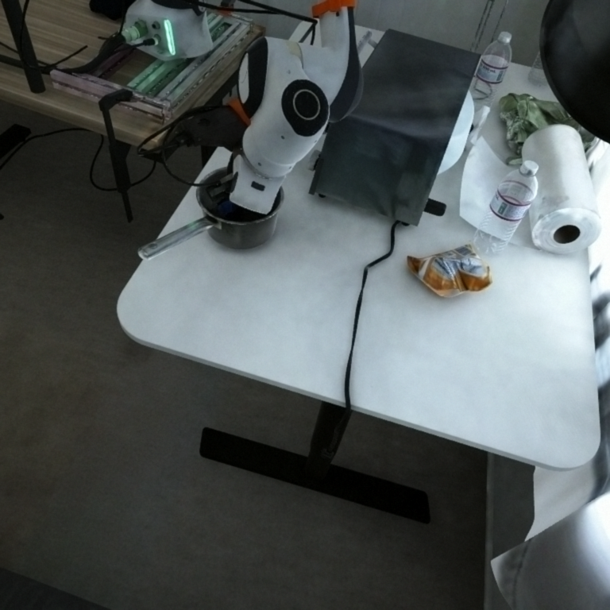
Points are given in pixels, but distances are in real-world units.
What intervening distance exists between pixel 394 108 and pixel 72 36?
0.911m

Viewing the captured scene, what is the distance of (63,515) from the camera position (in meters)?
1.355

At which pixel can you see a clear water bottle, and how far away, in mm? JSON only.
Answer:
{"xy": [522, 187], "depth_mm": 890}

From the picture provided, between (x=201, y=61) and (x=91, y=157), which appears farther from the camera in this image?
(x=91, y=157)

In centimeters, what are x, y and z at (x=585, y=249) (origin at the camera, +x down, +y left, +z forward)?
(-11.3, -56.6, 106.1)

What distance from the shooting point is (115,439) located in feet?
4.885

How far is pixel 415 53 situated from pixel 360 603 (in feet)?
4.159

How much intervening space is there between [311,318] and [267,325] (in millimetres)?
77

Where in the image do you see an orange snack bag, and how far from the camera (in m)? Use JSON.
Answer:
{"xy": [453, 268], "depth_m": 0.922}

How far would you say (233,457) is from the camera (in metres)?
1.461

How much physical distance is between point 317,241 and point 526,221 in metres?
0.447

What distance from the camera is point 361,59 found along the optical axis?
1430 mm

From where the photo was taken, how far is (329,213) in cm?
104.9

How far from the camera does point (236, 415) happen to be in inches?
61.76

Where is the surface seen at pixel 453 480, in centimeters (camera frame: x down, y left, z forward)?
(50.4, -42.6, 151.6)

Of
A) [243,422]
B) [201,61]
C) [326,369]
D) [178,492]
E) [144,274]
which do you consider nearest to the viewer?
[326,369]

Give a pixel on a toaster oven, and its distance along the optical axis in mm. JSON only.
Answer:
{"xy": [367, 147], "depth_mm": 927}

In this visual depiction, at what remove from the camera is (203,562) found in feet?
4.338

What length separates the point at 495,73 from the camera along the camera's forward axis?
120.5 centimetres

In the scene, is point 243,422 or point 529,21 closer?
point 243,422
